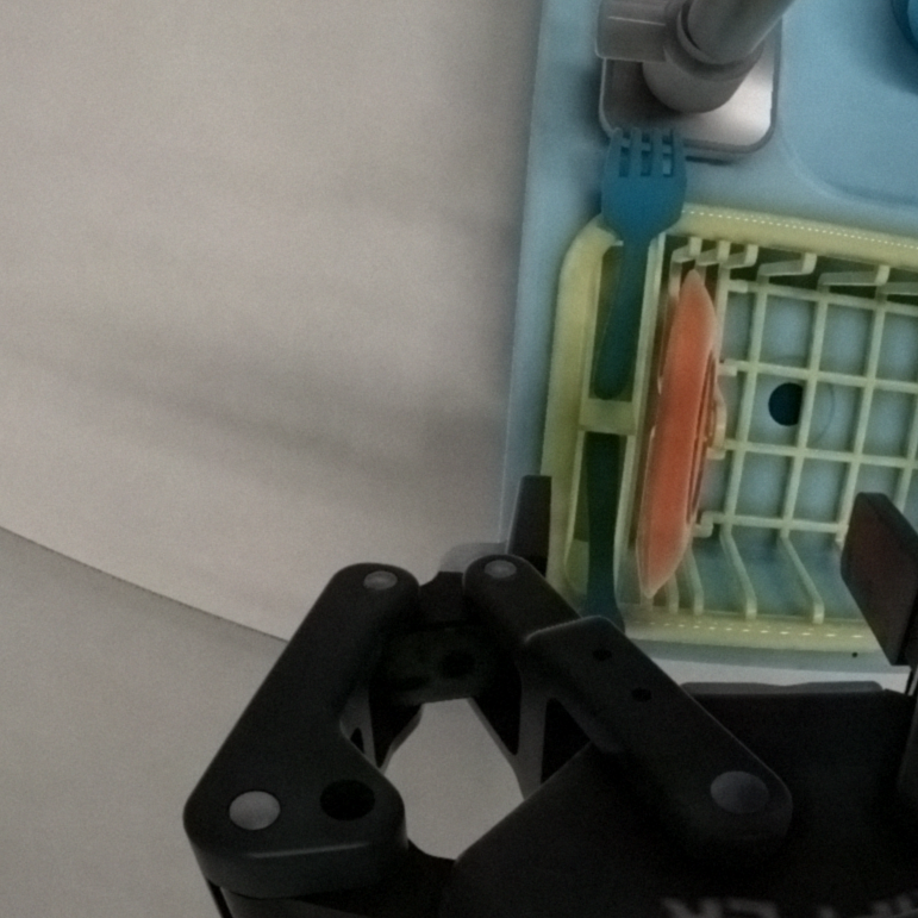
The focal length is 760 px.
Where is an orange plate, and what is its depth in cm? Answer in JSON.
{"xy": [694, 368], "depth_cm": 18.8}
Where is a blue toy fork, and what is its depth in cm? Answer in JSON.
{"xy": [649, 193], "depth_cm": 20.3}
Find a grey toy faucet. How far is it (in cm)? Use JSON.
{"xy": [720, 33], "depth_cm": 13.6}
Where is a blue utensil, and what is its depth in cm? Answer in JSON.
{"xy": [605, 474], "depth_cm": 25.6}
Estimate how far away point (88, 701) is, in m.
0.281
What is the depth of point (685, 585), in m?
0.276
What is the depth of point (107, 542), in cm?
37.0
